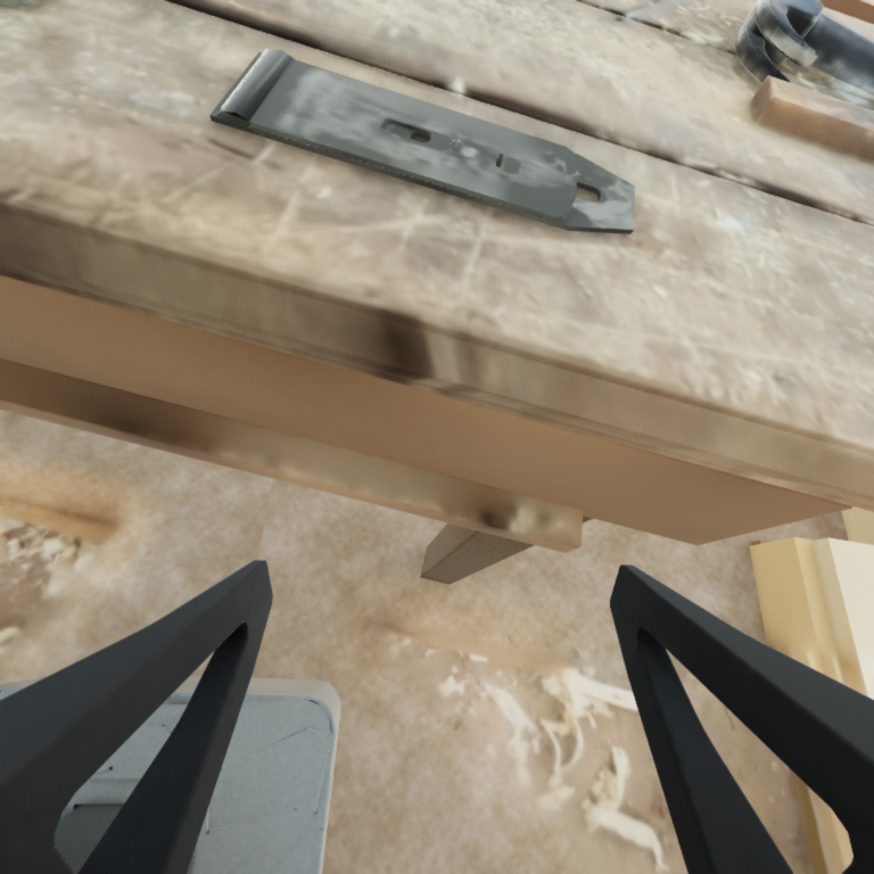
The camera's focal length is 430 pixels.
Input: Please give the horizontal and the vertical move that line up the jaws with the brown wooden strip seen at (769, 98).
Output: right by 183 mm, up by 147 mm
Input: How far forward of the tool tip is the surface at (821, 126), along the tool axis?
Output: 211 mm
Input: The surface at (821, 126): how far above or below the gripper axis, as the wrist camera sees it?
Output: up by 133 mm
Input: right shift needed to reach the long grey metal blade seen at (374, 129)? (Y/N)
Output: N
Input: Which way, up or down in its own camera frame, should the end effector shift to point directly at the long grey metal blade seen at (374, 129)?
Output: up
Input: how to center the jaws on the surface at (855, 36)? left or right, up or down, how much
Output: right by 255 mm, up by 188 mm
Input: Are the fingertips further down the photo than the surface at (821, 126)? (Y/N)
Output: Y
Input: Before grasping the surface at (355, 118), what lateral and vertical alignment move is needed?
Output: left by 36 mm, up by 123 mm
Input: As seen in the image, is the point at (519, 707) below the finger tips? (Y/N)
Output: Y
